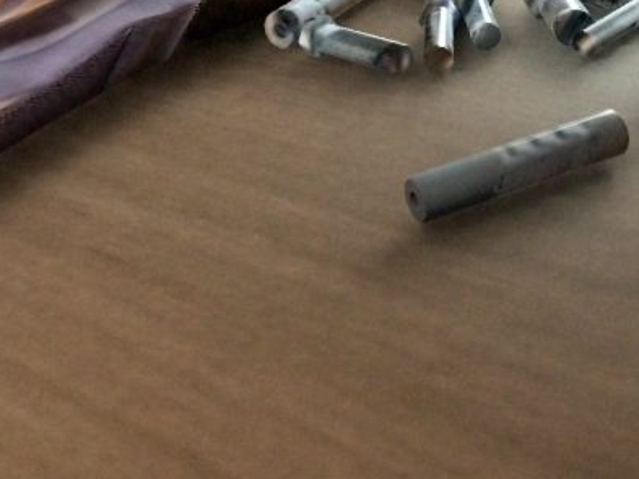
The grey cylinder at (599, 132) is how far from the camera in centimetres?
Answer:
24.6 cm
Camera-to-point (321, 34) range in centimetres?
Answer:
33.1 cm
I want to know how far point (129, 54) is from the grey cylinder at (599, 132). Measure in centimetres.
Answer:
13.5 cm
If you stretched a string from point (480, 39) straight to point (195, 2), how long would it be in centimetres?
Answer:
7.7 cm
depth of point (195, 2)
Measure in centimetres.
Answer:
32.5 cm
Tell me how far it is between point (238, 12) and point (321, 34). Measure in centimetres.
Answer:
4.0 cm
